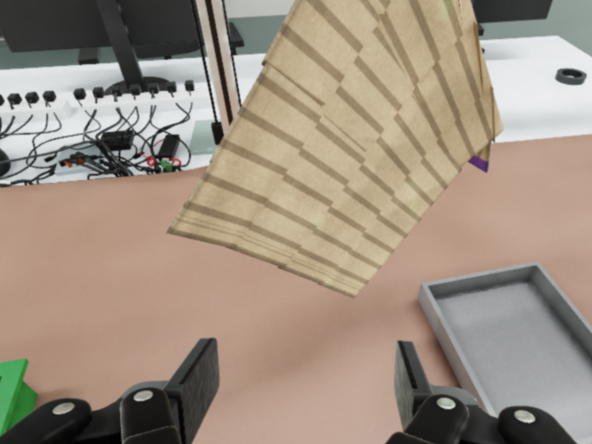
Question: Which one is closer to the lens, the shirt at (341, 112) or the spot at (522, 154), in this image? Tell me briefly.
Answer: The shirt at (341, 112), I think.

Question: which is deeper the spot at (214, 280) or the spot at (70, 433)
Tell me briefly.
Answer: The spot at (214, 280).

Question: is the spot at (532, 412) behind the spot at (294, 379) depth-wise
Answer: no

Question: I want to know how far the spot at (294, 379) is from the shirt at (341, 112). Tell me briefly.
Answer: They're about 0.382 m apart.

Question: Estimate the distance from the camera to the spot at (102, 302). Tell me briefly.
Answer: Maybe 0.707 m.

